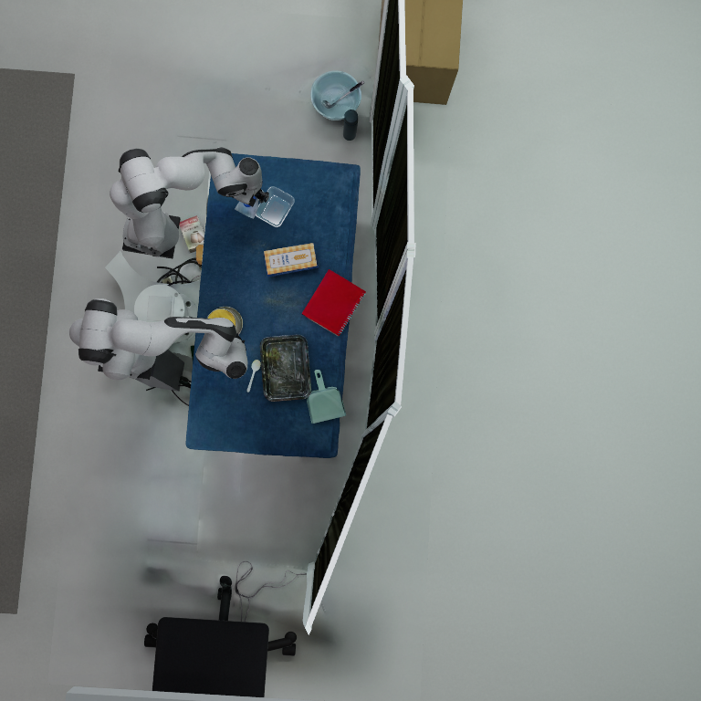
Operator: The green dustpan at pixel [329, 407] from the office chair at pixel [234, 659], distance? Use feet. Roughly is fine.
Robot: Roughly 4 feet.
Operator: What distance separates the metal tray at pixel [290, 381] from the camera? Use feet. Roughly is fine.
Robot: Roughly 12 feet.
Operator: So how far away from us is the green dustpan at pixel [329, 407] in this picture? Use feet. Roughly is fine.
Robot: Roughly 12 feet.
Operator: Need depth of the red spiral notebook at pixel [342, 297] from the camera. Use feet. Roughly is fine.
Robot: Roughly 13 feet.
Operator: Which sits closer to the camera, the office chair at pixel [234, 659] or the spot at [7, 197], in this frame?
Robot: The office chair at pixel [234, 659].
